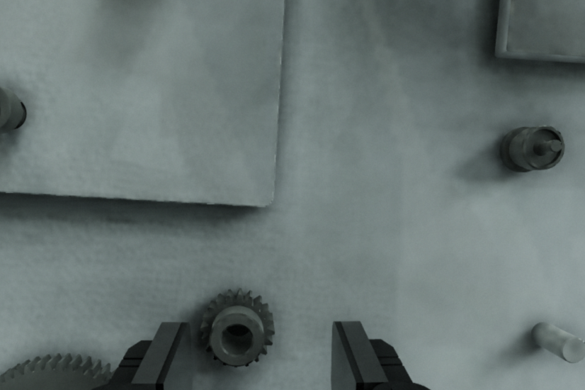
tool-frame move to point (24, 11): 6.5 centimeters to the left, 8.9 centimeters up and 3.3 centimeters forward
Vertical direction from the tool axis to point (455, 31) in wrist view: up
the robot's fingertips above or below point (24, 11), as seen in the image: below
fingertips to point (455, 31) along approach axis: 4.9 centimeters
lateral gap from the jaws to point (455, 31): 5.9 centimeters to the right
